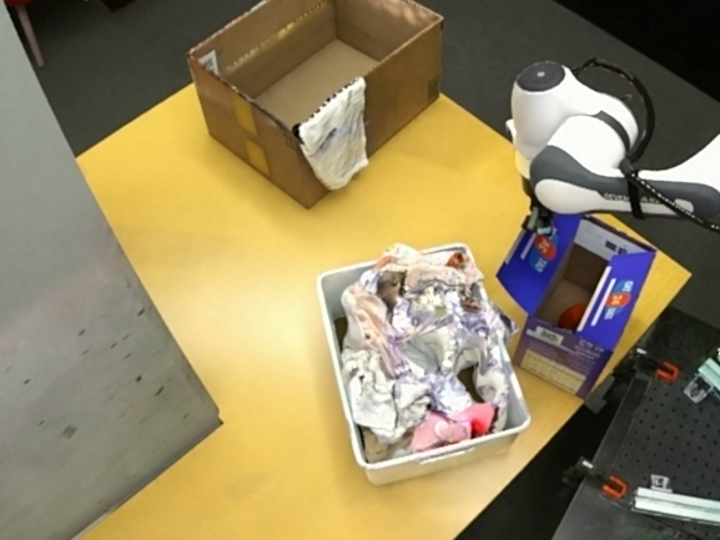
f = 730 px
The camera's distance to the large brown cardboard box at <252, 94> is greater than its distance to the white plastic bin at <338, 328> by 0.32 m.
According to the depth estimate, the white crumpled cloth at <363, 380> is 1.24 m from the camera.
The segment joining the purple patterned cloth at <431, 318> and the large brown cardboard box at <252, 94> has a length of 0.83 m.
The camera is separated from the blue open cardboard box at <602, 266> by 1.38 m.
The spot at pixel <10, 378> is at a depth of 0.87 m.
